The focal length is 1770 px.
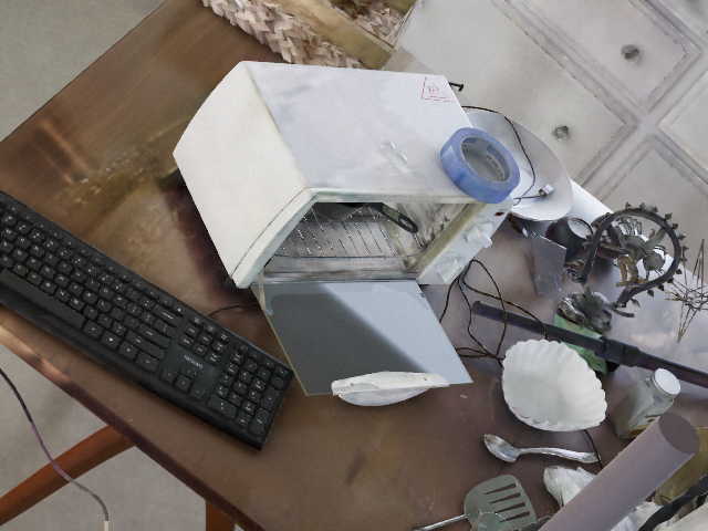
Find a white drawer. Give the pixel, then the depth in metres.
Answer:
(623, 32), 3.794 metres

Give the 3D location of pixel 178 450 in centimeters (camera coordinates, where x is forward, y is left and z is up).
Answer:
(202.9, 20.1, -21.2)

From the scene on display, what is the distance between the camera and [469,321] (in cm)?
243.8

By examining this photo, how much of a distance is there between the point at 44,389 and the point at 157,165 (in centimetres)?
80.8

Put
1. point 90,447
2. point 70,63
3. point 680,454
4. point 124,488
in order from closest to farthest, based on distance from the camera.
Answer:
point 680,454
point 90,447
point 124,488
point 70,63

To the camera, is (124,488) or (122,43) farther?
(124,488)

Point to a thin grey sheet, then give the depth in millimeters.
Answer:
(549, 273), 2585 millimeters

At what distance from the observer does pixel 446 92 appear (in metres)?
2.407

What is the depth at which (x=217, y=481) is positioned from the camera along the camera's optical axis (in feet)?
6.659

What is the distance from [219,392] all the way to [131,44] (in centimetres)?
60.3

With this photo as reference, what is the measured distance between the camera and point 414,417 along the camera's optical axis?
89.40 inches

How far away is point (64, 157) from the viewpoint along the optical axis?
2245mm

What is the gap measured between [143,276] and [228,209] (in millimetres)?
135

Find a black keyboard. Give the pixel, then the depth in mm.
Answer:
(168, 330), 2112 mm

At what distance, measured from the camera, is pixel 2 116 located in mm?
3387

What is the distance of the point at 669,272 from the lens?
98.37 inches

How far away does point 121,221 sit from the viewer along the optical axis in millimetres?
2223

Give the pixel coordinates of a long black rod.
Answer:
[637, 358]

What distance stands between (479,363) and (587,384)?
152mm

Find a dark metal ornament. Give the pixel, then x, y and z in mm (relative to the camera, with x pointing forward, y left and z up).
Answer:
[639,249], at (2491, -401, 23)

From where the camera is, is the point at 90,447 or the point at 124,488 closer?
the point at 90,447

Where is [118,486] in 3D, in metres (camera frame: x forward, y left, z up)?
(2.959, 0.392, -0.368)
